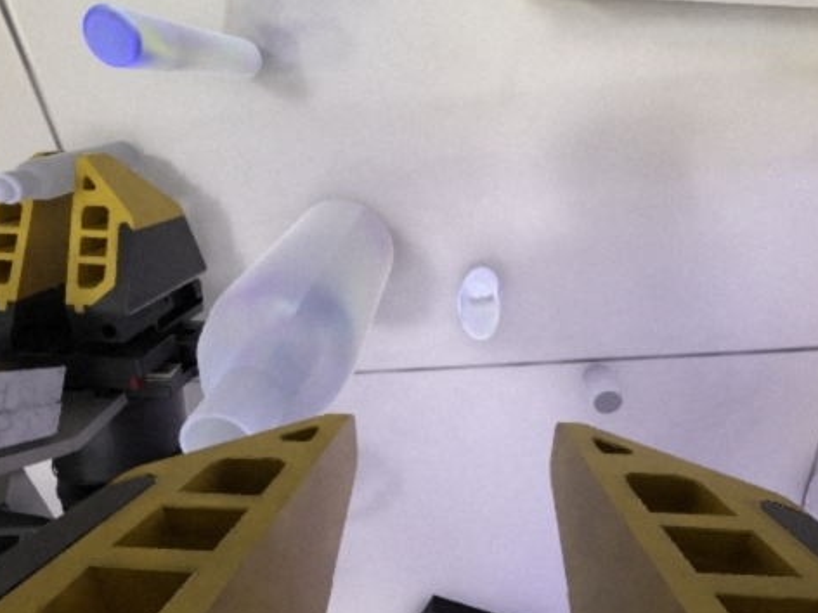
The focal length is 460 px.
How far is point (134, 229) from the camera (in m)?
0.19
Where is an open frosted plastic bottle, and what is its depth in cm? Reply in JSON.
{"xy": [246, 357], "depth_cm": 13.2}
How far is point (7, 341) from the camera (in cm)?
18.3
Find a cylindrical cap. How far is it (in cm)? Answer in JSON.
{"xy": [605, 388], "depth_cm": 24.3}
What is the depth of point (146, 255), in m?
0.19
